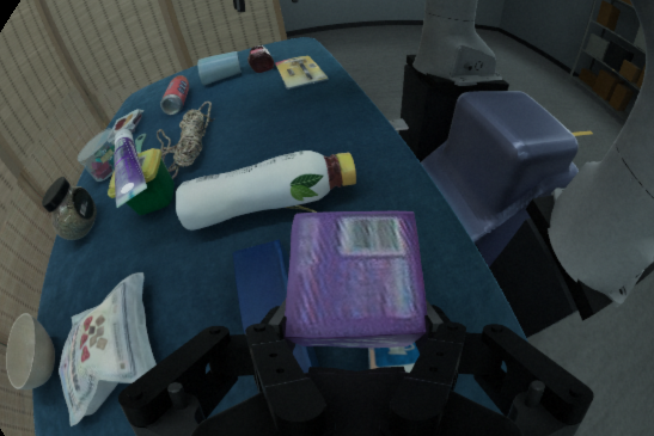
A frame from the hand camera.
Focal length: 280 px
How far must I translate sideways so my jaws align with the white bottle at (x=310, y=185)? 1.9 inches to the left or so.
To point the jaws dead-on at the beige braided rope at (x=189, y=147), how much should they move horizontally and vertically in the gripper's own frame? Go 10.5 inches to the left and 6.1 inches up.
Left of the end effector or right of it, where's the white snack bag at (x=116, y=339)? It's left for the white snack bag at (x=116, y=339).
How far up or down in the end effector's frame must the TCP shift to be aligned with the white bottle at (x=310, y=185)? You'd move 3.1 inches up.
